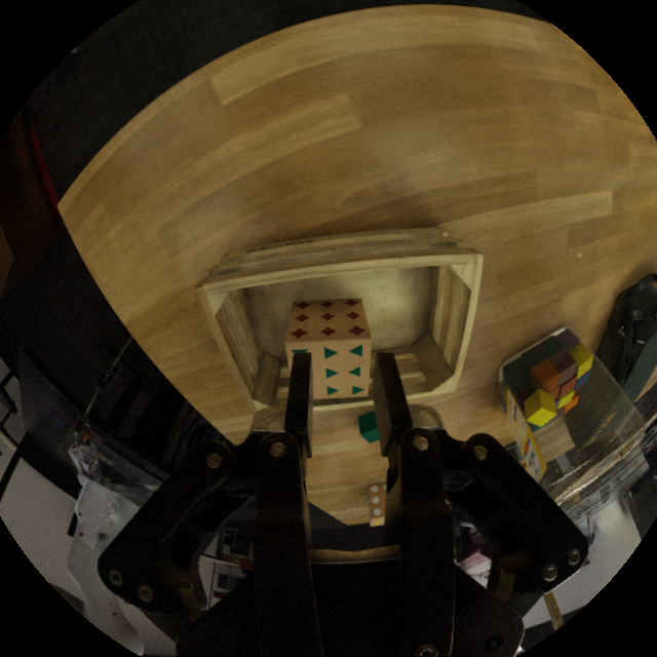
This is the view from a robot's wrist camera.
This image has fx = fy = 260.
**Question:** Robot, how far forward along the gripper's pointing direction is the wooden crate at <397, 274> from your fingertips, in centimeters? Format: JSON
**Answer:** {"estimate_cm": 9.6}

**Question:** Which one's nearer to the gripper jaws — the spot at pixel <376, 113> or the spot at pixel <567, 188>? Format: JSON
**Answer:** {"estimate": "spot at pixel <376, 113>"}

**Question:** how far ahead along the gripper direction is the spot at pixel <351, 97>
In centimeters, please. Format: JSON
**Answer:** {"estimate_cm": 10.3}

